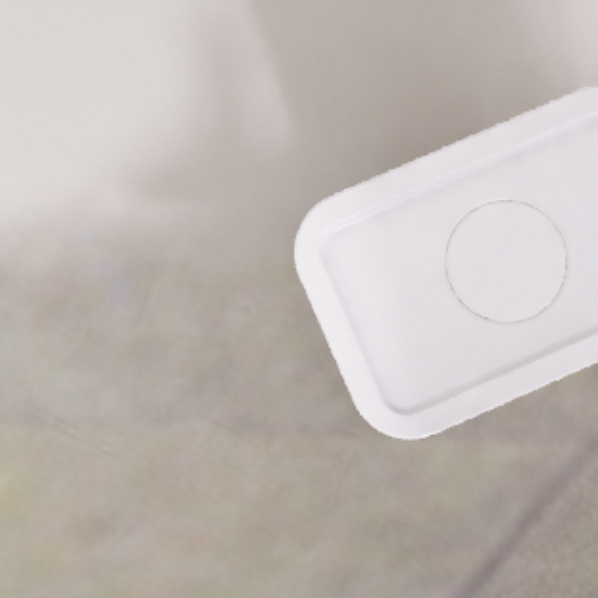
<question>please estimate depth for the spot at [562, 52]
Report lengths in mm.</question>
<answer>593mm</answer>
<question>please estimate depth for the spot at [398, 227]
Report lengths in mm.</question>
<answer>439mm</answer>
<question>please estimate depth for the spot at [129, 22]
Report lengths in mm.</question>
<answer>615mm</answer>
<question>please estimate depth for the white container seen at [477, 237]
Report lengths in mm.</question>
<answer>436mm</answer>
